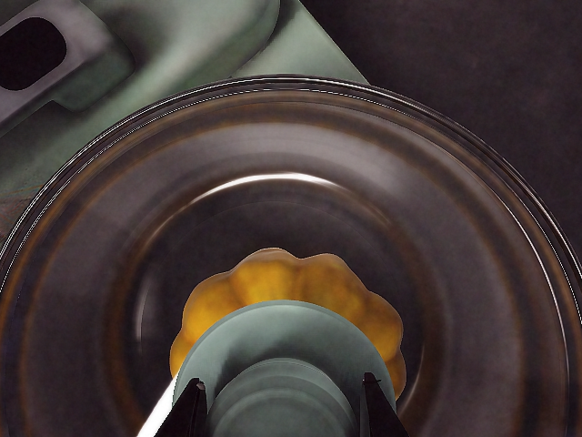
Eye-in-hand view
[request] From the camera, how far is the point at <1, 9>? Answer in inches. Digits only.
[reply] 8
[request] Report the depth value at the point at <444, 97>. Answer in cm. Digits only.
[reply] 31
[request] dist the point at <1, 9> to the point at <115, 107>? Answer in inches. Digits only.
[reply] 2
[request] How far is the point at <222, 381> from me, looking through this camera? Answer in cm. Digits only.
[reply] 14
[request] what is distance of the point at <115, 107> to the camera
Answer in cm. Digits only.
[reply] 22
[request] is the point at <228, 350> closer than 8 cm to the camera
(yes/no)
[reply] No.
